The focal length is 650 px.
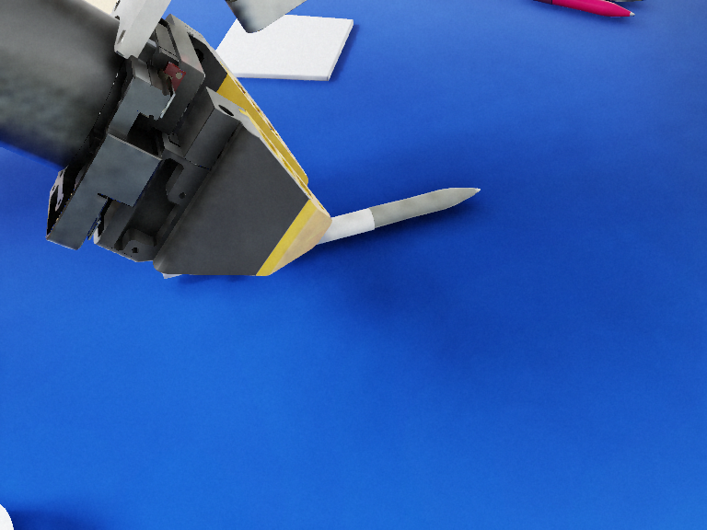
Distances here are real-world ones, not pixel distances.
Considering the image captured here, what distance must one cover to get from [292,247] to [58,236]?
8.0 cm

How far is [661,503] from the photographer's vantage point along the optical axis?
208mm

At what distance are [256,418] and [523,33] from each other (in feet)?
1.045

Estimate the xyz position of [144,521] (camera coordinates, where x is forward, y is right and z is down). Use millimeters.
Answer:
(211, -68, 83)

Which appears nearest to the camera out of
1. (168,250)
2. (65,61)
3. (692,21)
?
(65,61)

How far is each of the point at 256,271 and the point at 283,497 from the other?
0.260ft

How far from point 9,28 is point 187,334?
0.127 meters

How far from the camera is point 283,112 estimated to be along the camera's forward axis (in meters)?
0.374

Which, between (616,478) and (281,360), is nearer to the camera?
(616,478)

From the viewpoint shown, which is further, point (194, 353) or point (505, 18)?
point (505, 18)

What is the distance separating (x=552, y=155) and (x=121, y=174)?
0.737 feet

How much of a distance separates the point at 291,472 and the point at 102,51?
151 mm

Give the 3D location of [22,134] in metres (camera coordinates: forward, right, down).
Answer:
(0.206, -0.105, -0.041)

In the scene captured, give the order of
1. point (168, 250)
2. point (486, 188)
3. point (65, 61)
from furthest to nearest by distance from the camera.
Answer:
point (486, 188)
point (168, 250)
point (65, 61)

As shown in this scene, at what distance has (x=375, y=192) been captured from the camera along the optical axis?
32.1cm

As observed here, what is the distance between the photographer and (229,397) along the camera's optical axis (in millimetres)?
243

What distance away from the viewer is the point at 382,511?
0.690 feet

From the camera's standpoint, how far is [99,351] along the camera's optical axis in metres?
0.260

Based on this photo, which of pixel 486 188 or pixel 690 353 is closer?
pixel 690 353

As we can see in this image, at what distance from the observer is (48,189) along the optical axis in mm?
334

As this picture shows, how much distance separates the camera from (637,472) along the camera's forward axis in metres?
0.216

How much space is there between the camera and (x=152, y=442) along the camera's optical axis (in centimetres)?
23.1

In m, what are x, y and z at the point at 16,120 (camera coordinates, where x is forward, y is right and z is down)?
(0.201, -0.104, -0.045)
